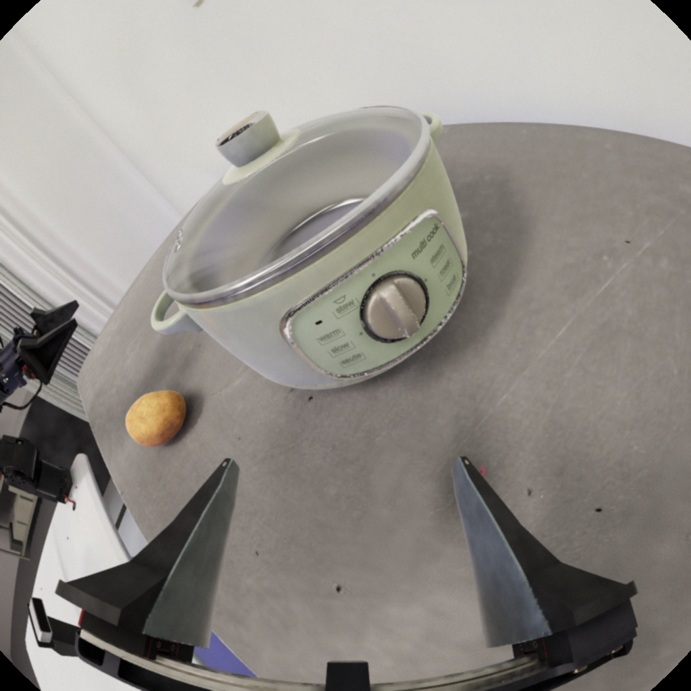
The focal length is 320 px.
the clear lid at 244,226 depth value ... 0.161m
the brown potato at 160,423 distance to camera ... 0.302m
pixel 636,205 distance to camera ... 0.217m
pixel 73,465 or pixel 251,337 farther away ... pixel 73,465
